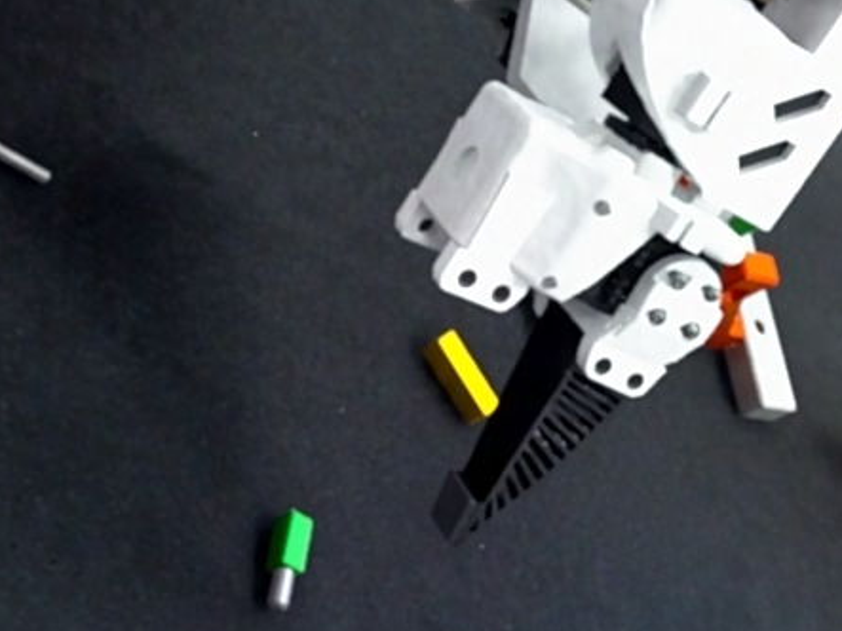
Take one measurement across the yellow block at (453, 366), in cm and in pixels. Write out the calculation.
Actual span ≈ 2.7 cm
Endpoints: (435, 338), (484, 415)
Apparent span = √((484 − 435)² + (415 − 338)²) = 91 px
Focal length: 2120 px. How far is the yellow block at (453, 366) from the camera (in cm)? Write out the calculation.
Distance from the camera = focal length × actual span ÷ apparent span = 2120 × 2.7 ÷ 91 = 62.9 cm
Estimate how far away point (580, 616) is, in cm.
62.2
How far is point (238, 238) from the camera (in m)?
0.584
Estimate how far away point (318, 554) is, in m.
0.562
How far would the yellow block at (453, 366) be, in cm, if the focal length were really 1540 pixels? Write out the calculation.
Distance from the camera = focal length × actual span ÷ apparent span = 1540 × 2.7 ÷ 91 = 45.7 cm
